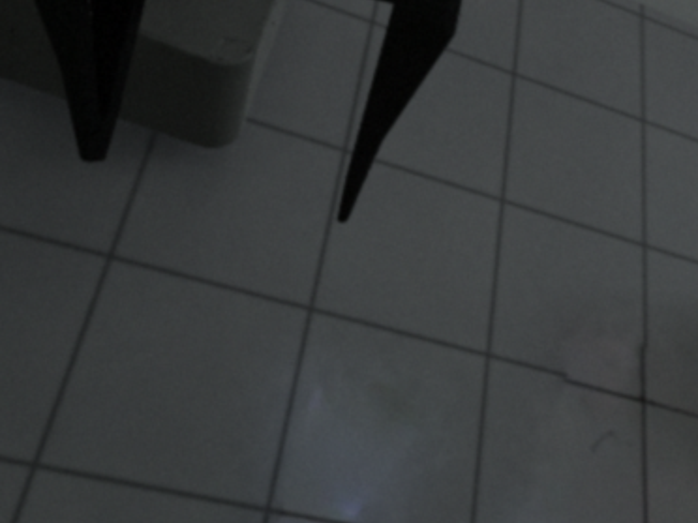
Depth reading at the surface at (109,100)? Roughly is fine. 25 cm
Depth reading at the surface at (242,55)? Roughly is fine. 85 cm
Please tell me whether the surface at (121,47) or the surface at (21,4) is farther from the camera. The surface at (21,4)
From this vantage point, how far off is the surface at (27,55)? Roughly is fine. 90 cm
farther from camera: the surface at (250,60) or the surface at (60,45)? The surface at (250,60)
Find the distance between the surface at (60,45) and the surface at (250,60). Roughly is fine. 66 cm
